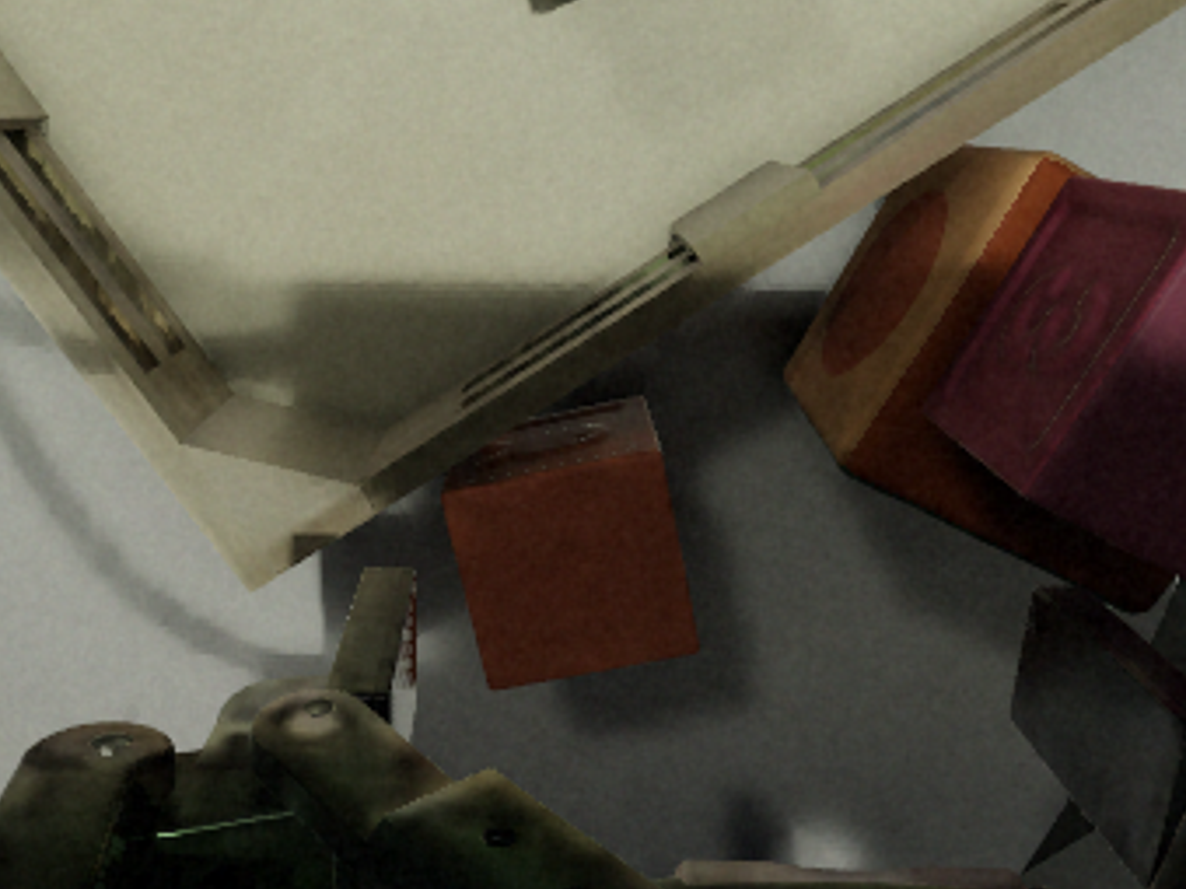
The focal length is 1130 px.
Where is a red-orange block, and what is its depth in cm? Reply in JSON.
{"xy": [589, 526], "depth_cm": 26.7}
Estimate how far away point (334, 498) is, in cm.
26.7
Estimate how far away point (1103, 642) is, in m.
0.138
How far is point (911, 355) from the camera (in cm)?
22.7
